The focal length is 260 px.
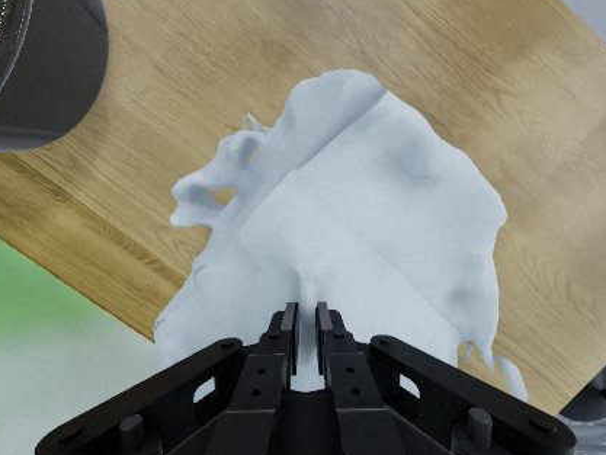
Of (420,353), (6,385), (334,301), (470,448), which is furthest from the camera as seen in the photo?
(6,385)

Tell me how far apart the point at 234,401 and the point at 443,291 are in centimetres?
18.5

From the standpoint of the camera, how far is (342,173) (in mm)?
156

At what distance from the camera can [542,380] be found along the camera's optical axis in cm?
38.2

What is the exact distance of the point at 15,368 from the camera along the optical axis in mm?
258

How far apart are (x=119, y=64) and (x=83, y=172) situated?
0.149 meters

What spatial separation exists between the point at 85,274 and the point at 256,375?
42.9cm

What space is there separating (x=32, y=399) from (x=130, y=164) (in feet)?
0.902

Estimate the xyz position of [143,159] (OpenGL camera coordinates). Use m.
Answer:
(-0.216, 0.090, -0.365)

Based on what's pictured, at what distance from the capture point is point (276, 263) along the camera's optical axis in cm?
16.5

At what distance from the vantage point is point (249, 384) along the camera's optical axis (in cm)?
7.1

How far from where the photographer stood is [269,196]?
16.4cm

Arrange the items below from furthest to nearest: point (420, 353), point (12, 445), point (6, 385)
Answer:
point (6, 385), point (12, 445), point (420, 353)

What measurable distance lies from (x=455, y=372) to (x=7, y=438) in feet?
1.140

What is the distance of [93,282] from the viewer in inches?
15.02

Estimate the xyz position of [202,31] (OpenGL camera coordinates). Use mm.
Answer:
(-127, 247, -350)

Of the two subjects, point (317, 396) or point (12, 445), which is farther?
point (12, 445)

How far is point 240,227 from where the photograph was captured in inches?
6.94

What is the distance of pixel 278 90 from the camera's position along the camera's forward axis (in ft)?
1.162

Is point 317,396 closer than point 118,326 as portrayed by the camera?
Yes

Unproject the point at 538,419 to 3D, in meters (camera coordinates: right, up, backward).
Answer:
(0.057, -0.047, -0.060)

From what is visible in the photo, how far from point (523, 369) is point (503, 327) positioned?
0.254 ft

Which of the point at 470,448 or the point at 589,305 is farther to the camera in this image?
the point at 589,305
